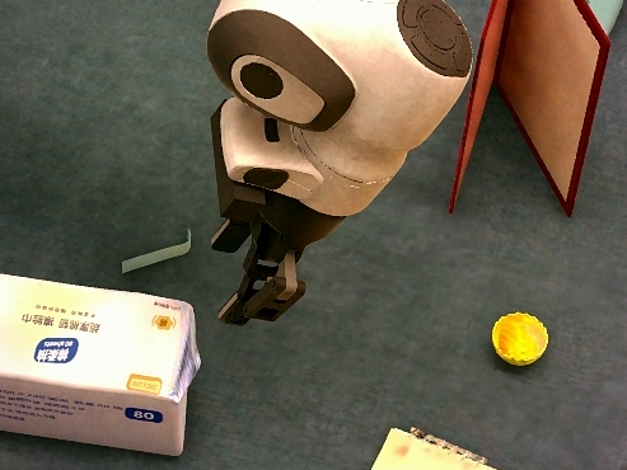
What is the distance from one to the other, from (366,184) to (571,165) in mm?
378

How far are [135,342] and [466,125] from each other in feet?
1.099

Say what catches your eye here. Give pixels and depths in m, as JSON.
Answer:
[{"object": "wipes pack", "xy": [43, 386], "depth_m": 1.947}, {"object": "red folder", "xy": [536, 84], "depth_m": 2.144}, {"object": "small yellow cup", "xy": [528, 332], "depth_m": 2.092}, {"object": "curled strip", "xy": [163, 253], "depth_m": 2.114}]

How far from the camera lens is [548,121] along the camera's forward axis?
2.142 metres

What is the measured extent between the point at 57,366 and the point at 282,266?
21.3cm

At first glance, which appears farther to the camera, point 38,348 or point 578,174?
point 578,174

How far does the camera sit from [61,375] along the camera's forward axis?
1943 mm

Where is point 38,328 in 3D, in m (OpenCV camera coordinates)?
(-0.219, 0.075, 1.966)

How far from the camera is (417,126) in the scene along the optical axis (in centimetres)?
173.9

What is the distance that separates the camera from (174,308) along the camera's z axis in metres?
1.984

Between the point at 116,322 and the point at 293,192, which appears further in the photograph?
the point at 116,322

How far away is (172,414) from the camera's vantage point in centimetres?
195.7

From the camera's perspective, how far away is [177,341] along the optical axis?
1967 mm

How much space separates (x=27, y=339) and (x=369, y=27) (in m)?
0.433

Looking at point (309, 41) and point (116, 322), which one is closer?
point (309, 41)

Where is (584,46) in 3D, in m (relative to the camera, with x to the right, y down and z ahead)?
(0.221, -0.154, 2.011)

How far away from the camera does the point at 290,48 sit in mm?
1703

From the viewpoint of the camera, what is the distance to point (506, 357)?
2061 mm
